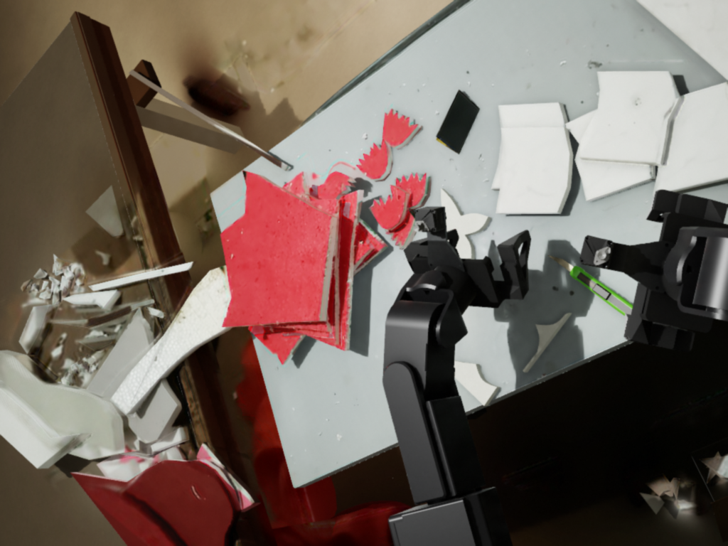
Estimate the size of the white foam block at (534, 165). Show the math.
Physical size ≈ 11.1 cm
Opposite edges: (534, 127), (534, 213)
Size in pixels = 213 − 127 = 86 px
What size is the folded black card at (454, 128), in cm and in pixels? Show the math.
Physical size ≈ 7.1 cm
Opposite edges: (446, 147), (469, 98)
Size in pixels = √((469 − 446)² + (147 − 98)²) = 54 px
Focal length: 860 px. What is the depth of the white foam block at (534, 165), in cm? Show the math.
Distance from the camera = focal length × physical size / size in pixels = 860 × 11.1 / 86 = 111.0 cm
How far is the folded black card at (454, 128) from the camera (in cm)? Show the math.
Distance from the camera = focal length × physical size / size in pixels = 860 × 7.1 / 54 = 113.1 cm
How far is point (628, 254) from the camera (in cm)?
78.3
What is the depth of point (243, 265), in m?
1.29
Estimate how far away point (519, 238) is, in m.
1.00
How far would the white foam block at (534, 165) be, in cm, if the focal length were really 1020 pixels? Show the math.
Distance from the camera = focal length × physical size / size in pixels = 1020 × 11.1 / 86 = 131.7 cm
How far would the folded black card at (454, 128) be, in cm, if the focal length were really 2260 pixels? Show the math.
Distance from the camera = focal length × physical size / size in pixels = 2260 × 7.1 / 54 = 297.1 cm
